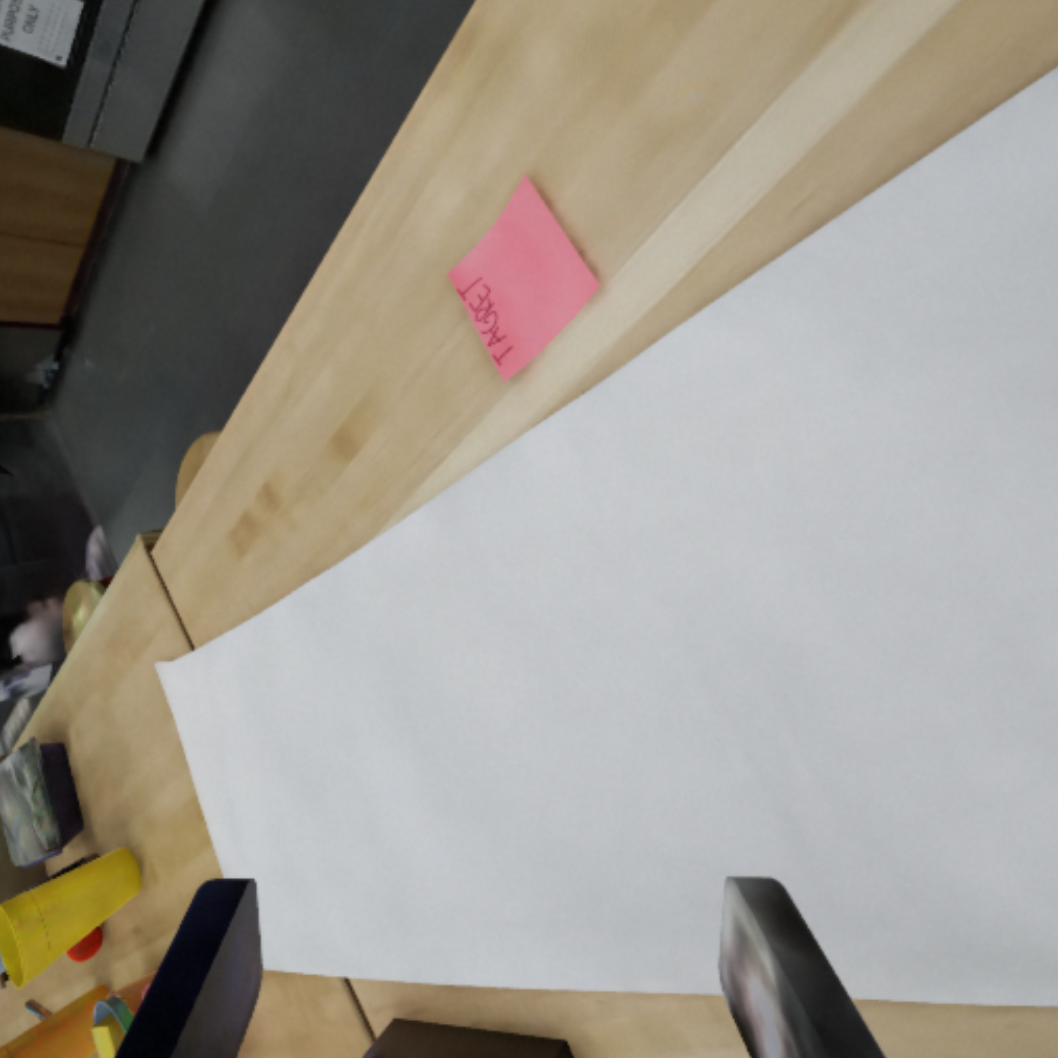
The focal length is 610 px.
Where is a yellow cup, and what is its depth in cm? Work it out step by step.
Location: (44, 923)
Opposite edges: (46, 882), (85, 934)
Size in the image = √((85 − 46)² + (934 − 882)²) = 65 px
True size ≈ 7.2 cm
Depth = focal length × true size ÷ size in the image = 610 × 7.2 ÷ 65 = 67.6 cm
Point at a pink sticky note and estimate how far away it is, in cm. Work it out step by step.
Location: (543, 289)
Opposite edges: (465, 310), (569, 240)
Size in the image = √((569 − 465)² + (310 − 240)²) = 125 px
True size ≈ 7.1 cm
Depth = focal length × true size ÷ size in the image = 610 × 7.1 ÷ 125 = 34.6 cm
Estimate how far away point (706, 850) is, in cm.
30.4
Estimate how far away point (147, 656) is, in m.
0.669
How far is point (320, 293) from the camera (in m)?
0.440
